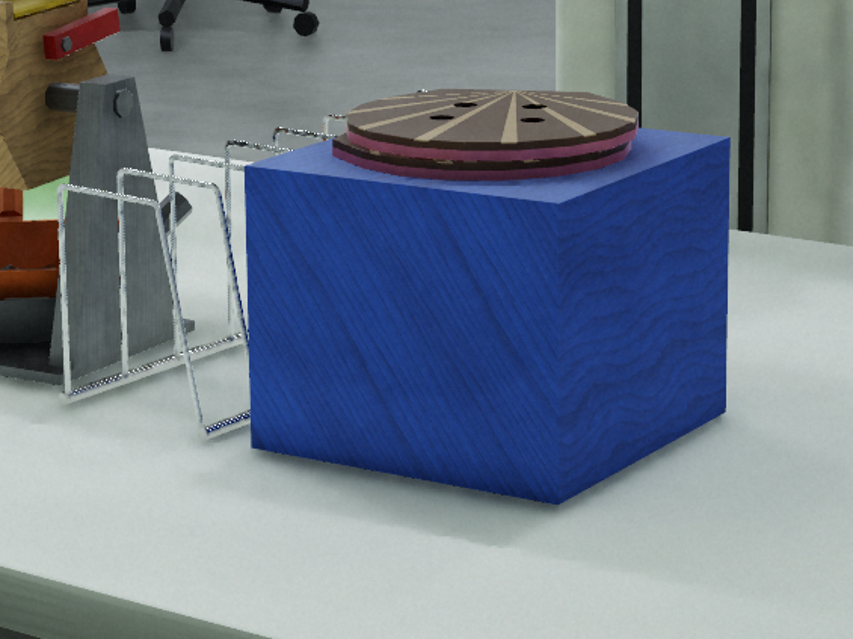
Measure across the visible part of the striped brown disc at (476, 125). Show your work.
Physical size ≈ 11.3 cm
Opposite edges: (345, 125), (638, 125)
Size in the image = 638 - 345 = 293 px
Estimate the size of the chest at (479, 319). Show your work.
Physical size ≈ 19.5 cm
Opposite edges: (247, 325), (727, 313)
Size in the image = sqrt((727 - 247)^2 + (325 - 313)^2) = 480 px
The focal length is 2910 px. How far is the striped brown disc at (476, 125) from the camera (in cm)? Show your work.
Depth = focal length * physical size / size in the image = 2910 * 11.3 / 293 = 112.2 cm
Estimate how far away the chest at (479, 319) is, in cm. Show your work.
Depth = focal length * physical size / size in the image = 2910 * 19.5 / 480 = 118.2 cm
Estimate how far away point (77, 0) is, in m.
1.30
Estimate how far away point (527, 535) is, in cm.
105.5
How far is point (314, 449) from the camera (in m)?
1.14
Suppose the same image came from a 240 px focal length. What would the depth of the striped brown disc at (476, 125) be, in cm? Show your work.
Depth = focal length * physical size / size in the image = 240 * 11.3 / 293 = 9.3 cm
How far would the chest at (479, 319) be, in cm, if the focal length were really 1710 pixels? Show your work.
Depth = focal length * physical size / size in the image = 1710 * 19.5 / 480 = 69.5 cm
